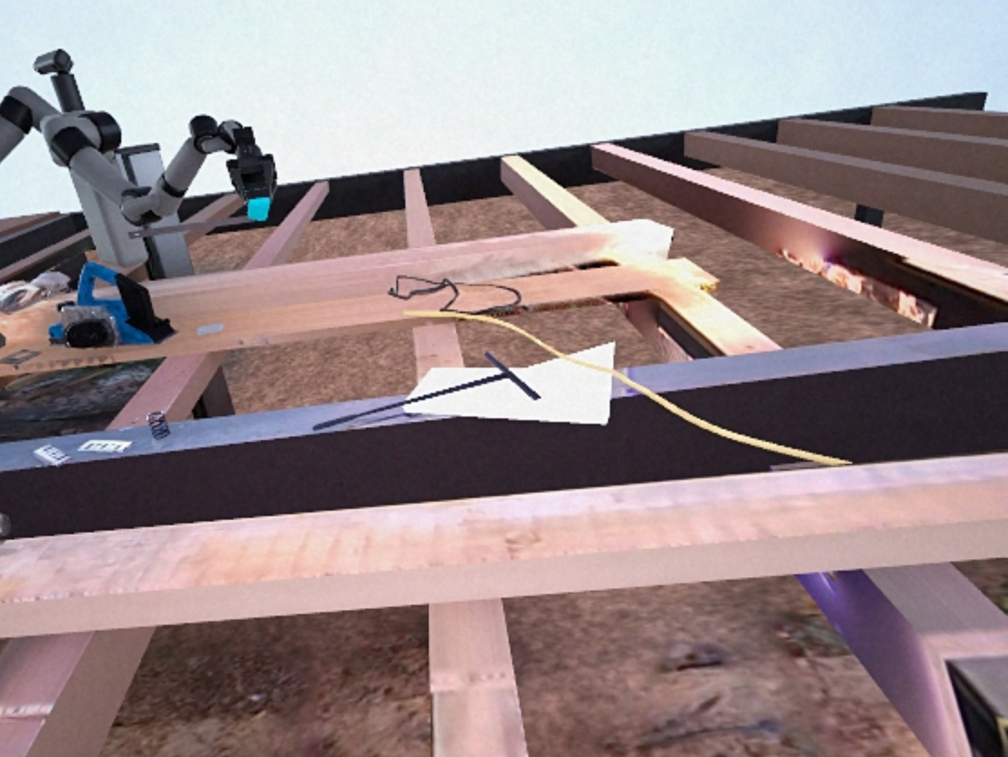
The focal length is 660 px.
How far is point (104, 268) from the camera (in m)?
1.347
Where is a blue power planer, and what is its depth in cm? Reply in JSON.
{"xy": [78, 325], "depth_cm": 134.3}
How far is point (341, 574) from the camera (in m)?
0.745
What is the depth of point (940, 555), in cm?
71.8
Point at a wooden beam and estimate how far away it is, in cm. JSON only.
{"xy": [75, 571], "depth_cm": 80.9}
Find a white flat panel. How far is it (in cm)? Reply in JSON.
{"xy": [589, 390], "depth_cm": 94.1}
